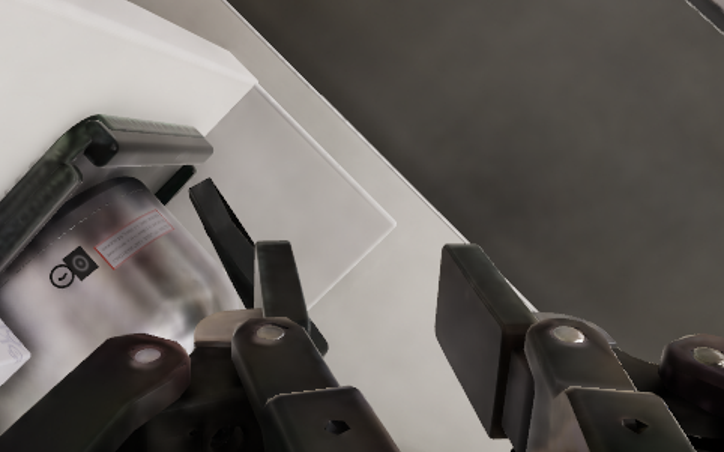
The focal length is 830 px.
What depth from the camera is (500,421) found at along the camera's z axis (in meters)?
0.147

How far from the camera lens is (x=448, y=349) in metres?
0.171

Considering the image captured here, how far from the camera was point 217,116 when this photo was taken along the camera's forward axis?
0.617 m

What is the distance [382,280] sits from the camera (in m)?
0.653

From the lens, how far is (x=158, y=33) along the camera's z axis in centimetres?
41.3

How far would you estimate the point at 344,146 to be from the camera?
64.6 cm

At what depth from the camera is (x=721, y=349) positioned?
134mm

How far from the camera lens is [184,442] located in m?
0.119

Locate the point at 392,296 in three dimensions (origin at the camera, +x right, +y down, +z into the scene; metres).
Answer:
(0.020, 0.053, 0.653)

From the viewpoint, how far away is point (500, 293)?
15.3cm

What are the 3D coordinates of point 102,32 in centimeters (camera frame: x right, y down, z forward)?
(-10.8, -8.1, 32.8)
